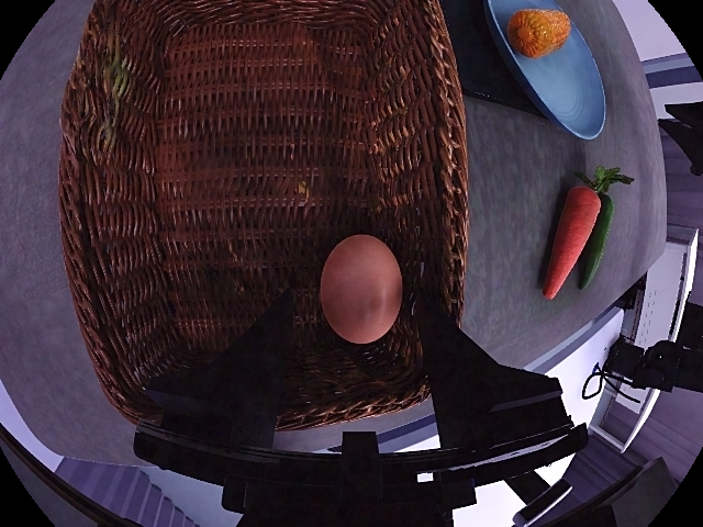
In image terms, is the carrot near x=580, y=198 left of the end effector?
no
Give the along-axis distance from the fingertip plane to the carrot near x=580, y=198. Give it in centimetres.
approx. 9.9 centimetres
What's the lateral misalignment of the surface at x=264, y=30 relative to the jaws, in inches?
left 2.4 inches
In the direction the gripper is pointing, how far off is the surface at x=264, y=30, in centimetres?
approx. 10.2 centimetres
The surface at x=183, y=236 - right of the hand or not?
no
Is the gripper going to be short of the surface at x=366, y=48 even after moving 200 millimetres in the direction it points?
no
